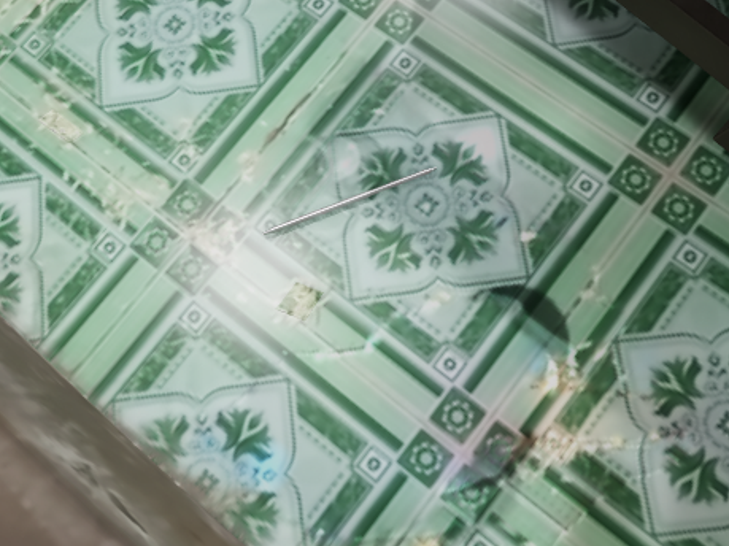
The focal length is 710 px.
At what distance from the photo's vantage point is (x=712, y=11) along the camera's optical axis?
1.824 ft

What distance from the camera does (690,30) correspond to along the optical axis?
0.566 metres

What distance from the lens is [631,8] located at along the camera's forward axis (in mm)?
591

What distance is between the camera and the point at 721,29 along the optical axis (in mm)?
554

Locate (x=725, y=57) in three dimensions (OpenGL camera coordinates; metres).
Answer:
(0.279, 0.167, -0.563)

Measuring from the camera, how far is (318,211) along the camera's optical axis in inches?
24.60

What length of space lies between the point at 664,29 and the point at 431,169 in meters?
0.216

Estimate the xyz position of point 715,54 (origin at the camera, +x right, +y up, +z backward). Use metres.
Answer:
(0.273, 0.171, -0.568)

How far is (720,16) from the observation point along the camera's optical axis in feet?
1.822

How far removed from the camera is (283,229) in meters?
0.625

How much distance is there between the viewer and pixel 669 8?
22.14 inches

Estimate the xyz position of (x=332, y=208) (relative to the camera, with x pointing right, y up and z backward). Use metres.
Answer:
(-0.028, 0.057, -0.626)

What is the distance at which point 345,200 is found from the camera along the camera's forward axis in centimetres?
62.6
